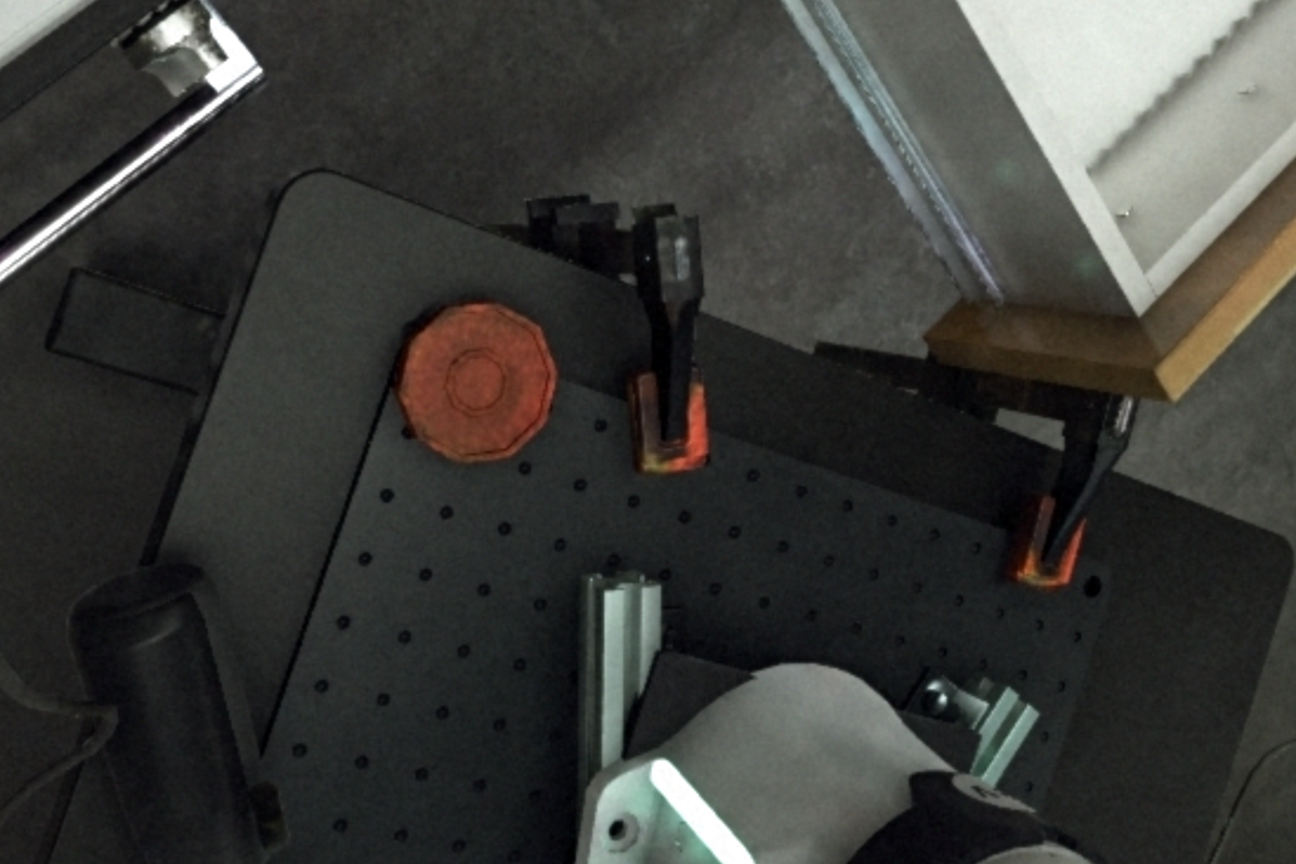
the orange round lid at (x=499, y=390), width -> Probably around 6.5 cm.
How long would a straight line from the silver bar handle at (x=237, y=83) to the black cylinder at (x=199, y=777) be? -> Approximately 32.6 cm.
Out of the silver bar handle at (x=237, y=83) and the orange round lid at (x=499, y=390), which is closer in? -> The orange round lid.
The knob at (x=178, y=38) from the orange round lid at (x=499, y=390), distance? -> Looks like 18.4 cm.
